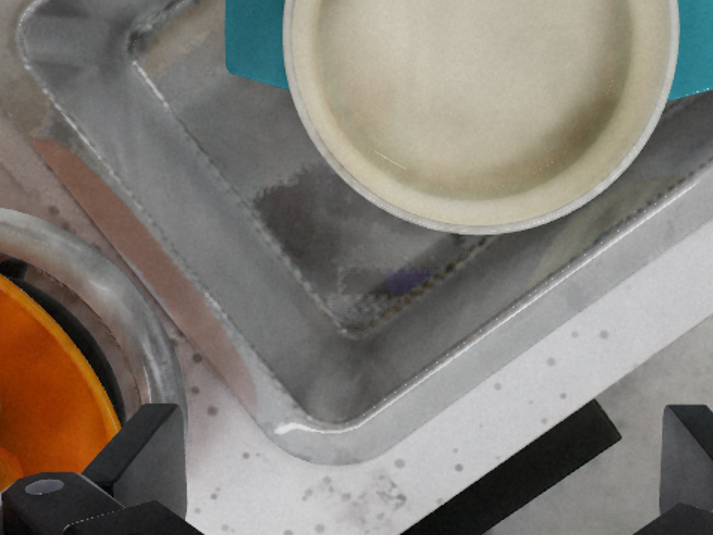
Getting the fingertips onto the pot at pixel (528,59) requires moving 3.8 centimetres right, 7.8 centimetres up and 18.4 centimetres forward.
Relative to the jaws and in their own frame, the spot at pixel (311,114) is 3.6 centimetres left, 5.9 centimetres up and 13.4 centimetres forward.
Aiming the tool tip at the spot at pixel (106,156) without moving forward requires 9.8 centimetres left and 4.7 centimetres up.
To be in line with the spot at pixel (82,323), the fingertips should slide 10.5 centimetres left.
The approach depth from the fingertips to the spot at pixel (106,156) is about 12.1 centimetres.
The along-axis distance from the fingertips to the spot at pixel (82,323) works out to 11.1 centimetres.
